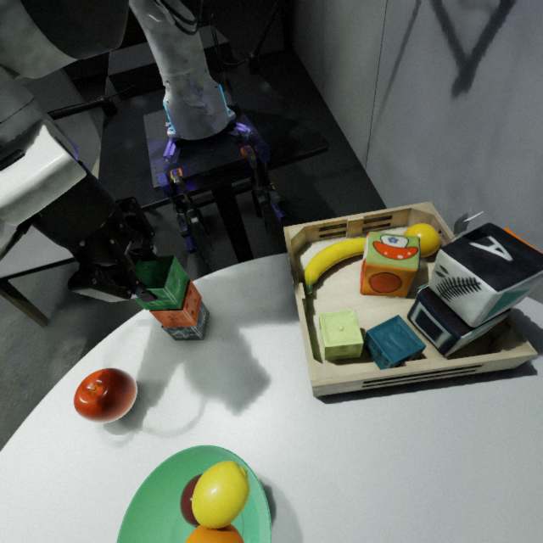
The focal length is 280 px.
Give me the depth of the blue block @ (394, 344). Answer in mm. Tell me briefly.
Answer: Close to 378 mm.
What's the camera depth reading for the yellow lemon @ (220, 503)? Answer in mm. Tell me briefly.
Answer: 274 mm, roughly.
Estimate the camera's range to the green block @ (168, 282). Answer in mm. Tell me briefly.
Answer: Looks like 369 mm.
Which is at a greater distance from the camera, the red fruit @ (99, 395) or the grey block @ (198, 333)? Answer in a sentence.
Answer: I think the grey block.
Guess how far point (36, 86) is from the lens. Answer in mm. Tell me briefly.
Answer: Estimated at 1267 mm.
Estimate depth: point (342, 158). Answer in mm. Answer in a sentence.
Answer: The depth is 2050 mm.
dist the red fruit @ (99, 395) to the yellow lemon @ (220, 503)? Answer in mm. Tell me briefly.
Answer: About 217 mm.
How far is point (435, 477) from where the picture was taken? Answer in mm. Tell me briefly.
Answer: Approximately 333 mm.
